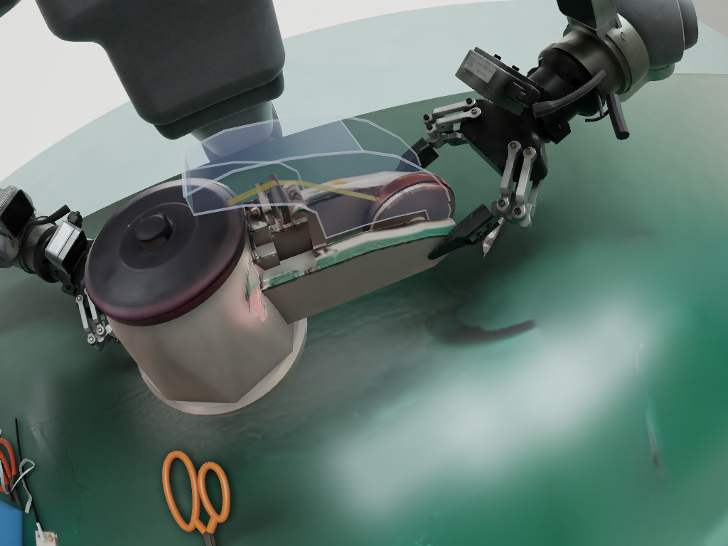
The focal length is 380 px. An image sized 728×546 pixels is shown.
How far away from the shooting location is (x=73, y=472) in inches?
11.55

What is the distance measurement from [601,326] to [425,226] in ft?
0.736

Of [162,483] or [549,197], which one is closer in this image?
[162,483]

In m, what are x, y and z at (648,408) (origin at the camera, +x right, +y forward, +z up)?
(0.276, 0.276, -0.131)

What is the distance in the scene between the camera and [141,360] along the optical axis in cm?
22.3

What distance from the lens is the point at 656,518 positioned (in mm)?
216

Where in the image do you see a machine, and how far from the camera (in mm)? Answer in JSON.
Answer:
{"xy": [259, 265], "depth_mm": 244}

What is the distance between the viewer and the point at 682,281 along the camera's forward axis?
343 millimetres

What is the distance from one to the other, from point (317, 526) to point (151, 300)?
0.739ft

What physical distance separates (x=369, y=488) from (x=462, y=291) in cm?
21.0

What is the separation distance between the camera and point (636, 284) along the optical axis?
1.152ft

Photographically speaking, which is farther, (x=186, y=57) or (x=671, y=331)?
(x=186, y=57)

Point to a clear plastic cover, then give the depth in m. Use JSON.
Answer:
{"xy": [307, 158], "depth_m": 0.205}

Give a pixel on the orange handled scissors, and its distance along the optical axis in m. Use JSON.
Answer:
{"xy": [210, 537], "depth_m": 0.256}

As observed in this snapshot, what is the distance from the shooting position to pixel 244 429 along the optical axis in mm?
318

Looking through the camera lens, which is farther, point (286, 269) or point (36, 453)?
point (36, 453)

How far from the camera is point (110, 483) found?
28.8 cm

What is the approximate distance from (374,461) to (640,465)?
0.250 meters

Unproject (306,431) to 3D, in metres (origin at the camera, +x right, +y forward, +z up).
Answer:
(-0.052, 0.313, -0.141)

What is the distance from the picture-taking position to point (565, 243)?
1.289ft
